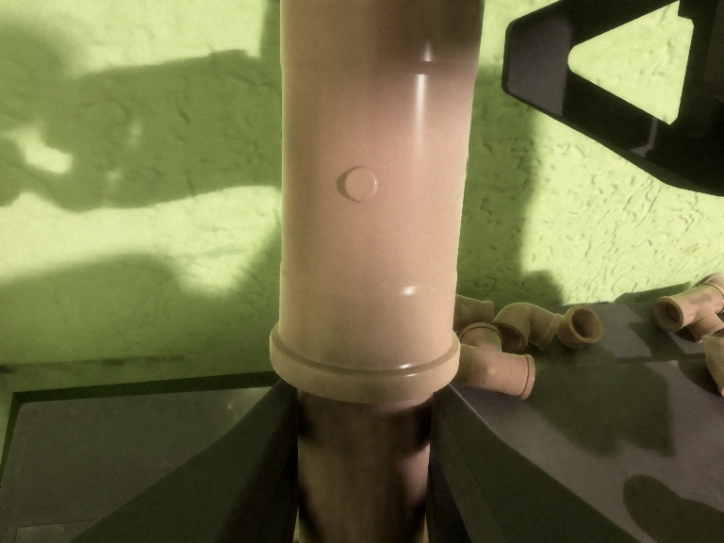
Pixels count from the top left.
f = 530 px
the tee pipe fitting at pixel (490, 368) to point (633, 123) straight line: 0.294 meters
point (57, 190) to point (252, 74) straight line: 0.141 meters
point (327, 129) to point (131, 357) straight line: 0.434 meters
